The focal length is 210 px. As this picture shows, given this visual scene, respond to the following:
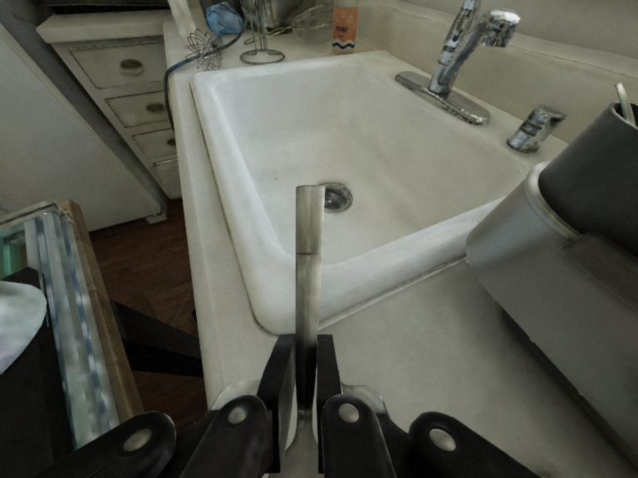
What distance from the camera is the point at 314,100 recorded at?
0.614 m

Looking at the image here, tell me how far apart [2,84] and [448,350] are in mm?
1417

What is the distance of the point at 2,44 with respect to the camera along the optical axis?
0.651m

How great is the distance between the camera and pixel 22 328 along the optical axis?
243mm

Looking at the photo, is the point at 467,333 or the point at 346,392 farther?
the point at 467,333

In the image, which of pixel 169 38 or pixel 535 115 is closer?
pixel 535 115

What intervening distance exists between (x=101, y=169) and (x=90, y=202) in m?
0.225

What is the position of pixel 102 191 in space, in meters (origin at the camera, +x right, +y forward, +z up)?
(-1.097, 1.073, 0.242)

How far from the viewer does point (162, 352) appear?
1.419ft

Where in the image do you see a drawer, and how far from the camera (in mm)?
(125, 65), 893 mm

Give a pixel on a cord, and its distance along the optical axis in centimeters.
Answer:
(165, 94), 54.0 centimeters

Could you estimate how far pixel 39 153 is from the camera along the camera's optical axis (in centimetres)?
87.0

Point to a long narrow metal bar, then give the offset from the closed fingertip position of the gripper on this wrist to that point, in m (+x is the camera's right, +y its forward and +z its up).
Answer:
(308,197), offset (-0.001, 0.044, 0.079)

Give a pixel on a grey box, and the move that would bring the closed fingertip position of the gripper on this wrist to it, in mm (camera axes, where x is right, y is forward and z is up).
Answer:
[580, 315], offset (138, 14, 13)

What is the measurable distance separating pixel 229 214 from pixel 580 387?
30.4cm

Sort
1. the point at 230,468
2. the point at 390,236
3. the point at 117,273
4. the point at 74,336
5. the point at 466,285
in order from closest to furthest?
the point at 230,468 < the point at 466,285 < the point at 74,336 < the point at 390,236 < the point at 117,273

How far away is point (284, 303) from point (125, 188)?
54.62 inches

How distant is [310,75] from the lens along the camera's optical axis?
56.5 cm

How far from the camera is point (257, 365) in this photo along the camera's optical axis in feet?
0.558

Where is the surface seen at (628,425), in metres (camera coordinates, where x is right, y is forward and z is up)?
(0.151, 0.103, -0.091)

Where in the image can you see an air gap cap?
(540,114)

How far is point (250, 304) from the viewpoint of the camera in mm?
198

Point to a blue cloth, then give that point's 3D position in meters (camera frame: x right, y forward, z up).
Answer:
(221,14), at (-0.318, 0.689, 0.732)
